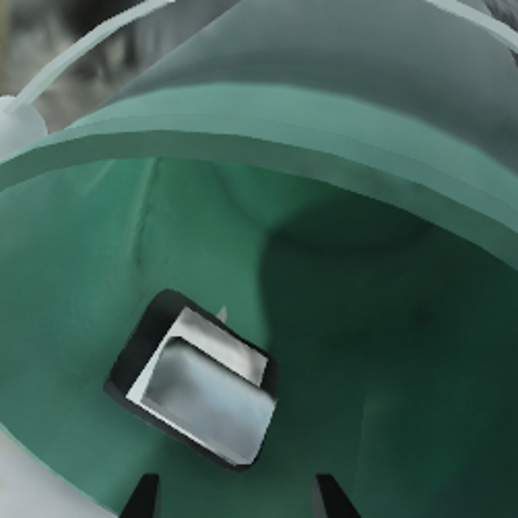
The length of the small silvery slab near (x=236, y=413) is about 4.9cm.
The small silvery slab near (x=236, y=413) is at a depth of 17.9cm.
